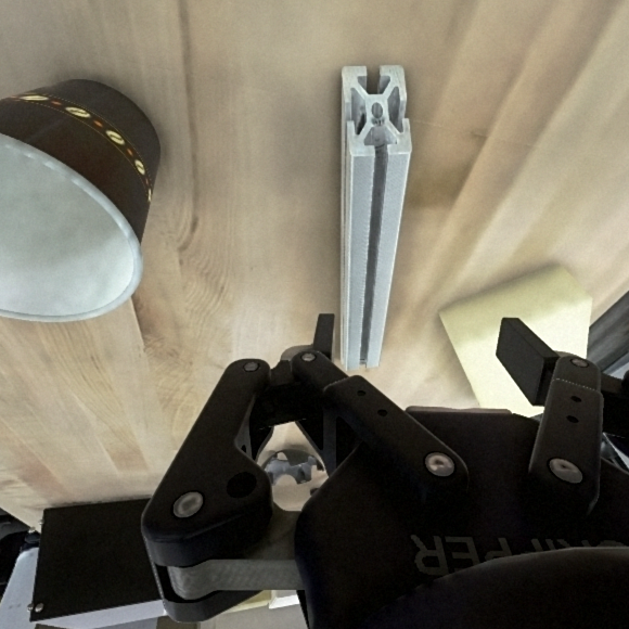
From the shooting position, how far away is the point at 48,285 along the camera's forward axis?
0.175 metres

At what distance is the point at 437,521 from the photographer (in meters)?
0.066

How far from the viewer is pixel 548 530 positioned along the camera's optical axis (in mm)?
63

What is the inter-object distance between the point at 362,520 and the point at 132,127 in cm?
20.1

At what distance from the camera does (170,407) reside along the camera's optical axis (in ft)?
1.471

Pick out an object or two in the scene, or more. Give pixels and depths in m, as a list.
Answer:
- paper cup (23, 175): 0.188 m
- dark grey curved component (300, 459): 0.554 m
- silver aluminium profile (362, 167): 0.191 m

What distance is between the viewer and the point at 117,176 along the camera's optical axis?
0.469ft

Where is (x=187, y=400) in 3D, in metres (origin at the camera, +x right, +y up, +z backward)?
(-0.154, -0.103, -0.441)

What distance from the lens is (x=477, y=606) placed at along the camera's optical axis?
1.39 inches

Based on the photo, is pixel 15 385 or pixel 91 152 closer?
pixel 91 152

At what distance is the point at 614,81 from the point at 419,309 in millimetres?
233

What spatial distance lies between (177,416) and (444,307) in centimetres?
36.6

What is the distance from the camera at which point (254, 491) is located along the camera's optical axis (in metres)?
0.072

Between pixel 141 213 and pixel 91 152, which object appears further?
pixel 141 213

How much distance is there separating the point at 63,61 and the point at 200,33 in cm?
7.2

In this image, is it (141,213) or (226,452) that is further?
(141,213)

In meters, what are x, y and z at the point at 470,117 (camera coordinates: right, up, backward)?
(0.106, 0.134, -0.207)

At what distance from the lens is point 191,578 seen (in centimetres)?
7.0
